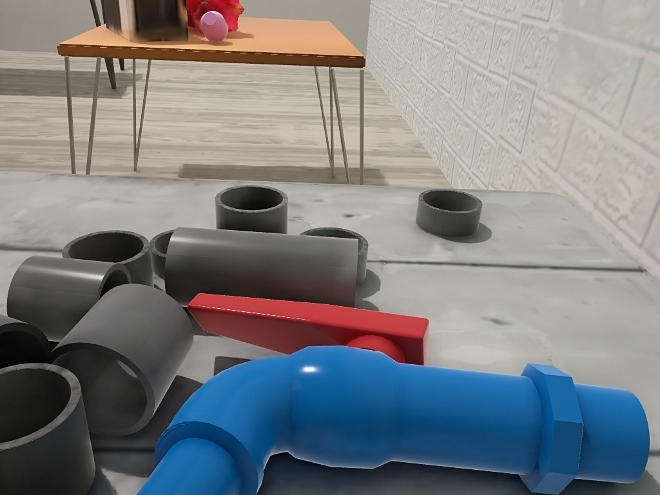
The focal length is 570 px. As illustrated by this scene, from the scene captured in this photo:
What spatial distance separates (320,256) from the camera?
0.169 m

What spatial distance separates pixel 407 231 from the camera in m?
0.244

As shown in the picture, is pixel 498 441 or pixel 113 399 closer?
pixel 498 441

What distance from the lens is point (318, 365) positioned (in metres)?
0.120

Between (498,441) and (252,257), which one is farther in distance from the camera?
(252,257)

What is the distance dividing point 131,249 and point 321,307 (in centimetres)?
8.1

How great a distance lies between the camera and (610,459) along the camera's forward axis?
0.386 feet

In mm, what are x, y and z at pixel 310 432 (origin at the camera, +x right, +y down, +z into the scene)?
(-4, 37, 115)

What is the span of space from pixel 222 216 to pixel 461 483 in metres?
0.120

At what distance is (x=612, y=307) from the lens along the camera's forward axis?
0.645ft

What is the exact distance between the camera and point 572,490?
0.414 ft

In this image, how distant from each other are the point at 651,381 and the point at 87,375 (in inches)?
6.00

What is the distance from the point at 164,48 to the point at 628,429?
26.37 inches

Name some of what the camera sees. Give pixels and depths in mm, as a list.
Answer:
- pink rounded toy [215,29]: 711 mm
- grey ring [441,218]: 237 mm
- blue plastic valve [320,411]: 115 mm
- orange table [247,40]: 766 mm

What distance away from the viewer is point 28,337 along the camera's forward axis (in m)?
0.135

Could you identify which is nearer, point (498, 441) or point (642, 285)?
point (498, 441)

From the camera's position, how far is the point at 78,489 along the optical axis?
11.5 cm

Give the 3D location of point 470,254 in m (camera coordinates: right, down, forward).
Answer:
(0.056, 0.003, 0.227)
